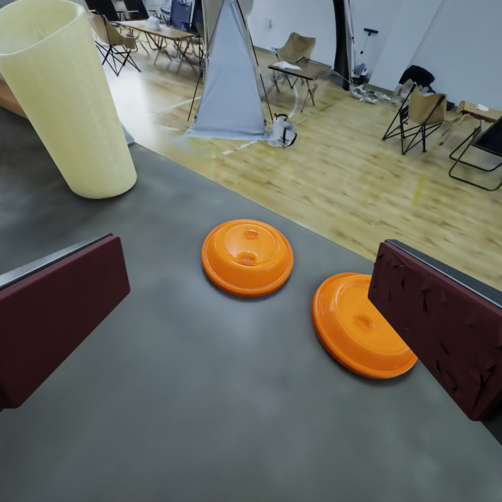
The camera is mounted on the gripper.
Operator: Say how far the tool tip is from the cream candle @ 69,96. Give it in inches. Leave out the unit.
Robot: 9
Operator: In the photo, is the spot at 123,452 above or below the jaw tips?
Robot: below
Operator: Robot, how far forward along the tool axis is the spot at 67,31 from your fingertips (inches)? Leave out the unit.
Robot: 5
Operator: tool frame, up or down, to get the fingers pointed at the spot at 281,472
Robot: down
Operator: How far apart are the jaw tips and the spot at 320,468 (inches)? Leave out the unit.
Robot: 6
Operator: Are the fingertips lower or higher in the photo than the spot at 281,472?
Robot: higher
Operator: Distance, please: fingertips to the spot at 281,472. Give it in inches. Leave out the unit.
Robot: 5
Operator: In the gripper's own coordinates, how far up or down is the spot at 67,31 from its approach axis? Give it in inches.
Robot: 5 up
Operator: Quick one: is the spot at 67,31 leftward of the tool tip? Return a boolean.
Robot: true
